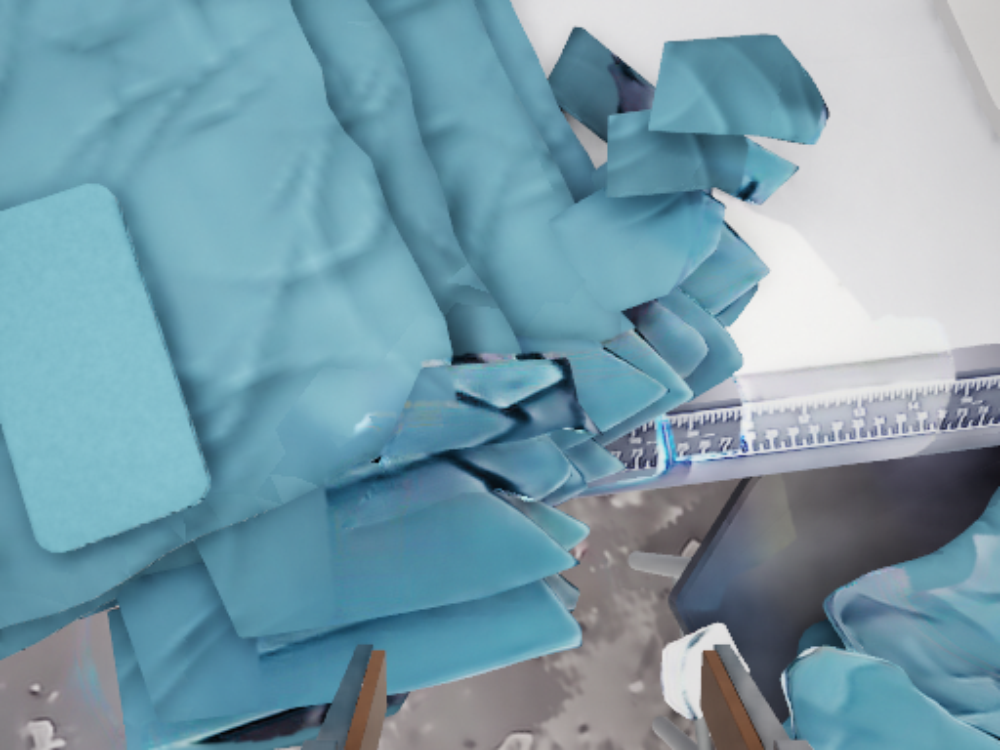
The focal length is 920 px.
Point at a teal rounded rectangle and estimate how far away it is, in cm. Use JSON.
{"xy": [100, 366], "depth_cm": 31.0}
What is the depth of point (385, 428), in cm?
32.4
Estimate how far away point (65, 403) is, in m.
0.31
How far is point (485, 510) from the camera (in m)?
0.32
